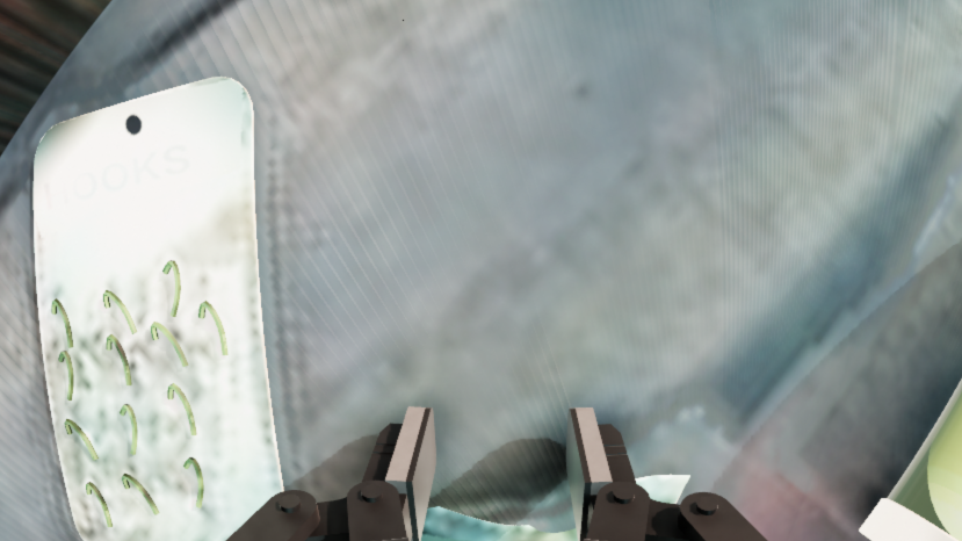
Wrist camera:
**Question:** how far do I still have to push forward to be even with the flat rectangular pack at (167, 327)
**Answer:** 0.6in

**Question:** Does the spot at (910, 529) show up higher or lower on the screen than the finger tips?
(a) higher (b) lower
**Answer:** (b)

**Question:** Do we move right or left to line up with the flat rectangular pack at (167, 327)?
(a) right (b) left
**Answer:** (b)

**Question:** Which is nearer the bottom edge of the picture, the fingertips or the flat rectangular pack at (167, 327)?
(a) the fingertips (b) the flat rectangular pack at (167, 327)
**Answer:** (a)

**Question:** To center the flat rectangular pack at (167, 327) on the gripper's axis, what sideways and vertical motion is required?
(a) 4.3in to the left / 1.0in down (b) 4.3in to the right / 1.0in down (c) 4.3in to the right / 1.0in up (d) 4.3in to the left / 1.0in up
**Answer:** (d)

